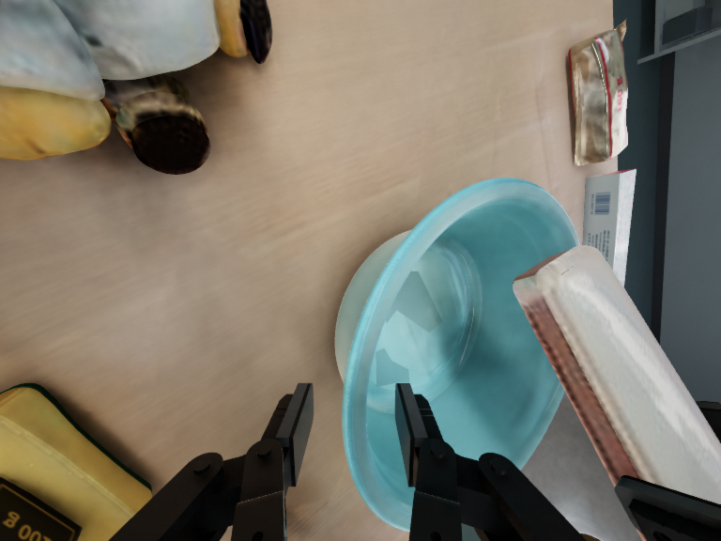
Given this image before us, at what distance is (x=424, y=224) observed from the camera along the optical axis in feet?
0.433

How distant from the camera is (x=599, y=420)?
4.75 inches

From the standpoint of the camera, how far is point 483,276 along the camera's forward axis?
0.279 m

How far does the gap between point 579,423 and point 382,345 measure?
0.248m

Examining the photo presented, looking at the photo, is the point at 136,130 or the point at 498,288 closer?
the point at 136,130

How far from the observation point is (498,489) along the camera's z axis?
0.080 meters

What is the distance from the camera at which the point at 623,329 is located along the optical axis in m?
0.125

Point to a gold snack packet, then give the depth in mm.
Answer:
(596, 124), 328 mm

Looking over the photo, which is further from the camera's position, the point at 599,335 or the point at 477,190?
the point at 477,190

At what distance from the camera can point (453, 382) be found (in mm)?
284

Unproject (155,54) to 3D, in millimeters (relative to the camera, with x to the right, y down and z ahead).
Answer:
(-81, -85, 107)

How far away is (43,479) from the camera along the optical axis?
120 millimetres

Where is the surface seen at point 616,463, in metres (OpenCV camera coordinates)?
(0.113, 0.085, 0.120)

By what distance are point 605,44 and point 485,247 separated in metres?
0.277

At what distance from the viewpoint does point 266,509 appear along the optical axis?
0.070m

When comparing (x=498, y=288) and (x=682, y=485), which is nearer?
(x=682, y=485)

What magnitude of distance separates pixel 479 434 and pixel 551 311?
173 mm

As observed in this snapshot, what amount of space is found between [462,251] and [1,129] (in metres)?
0.283
